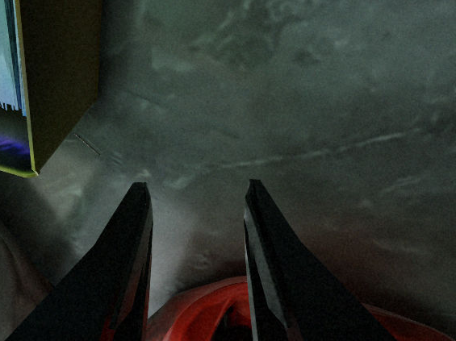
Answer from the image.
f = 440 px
remaining TCP advance to the point at (x=21, y=10)? In cm, please.
3.6 centimetres

left or right of the gripper, the point at (x=88, y=14)?
left

How deep is the point at (x=88, y=14) relative to the fingertips, in the gripper's pointing direction? In cm, please.
8.0 centimetres

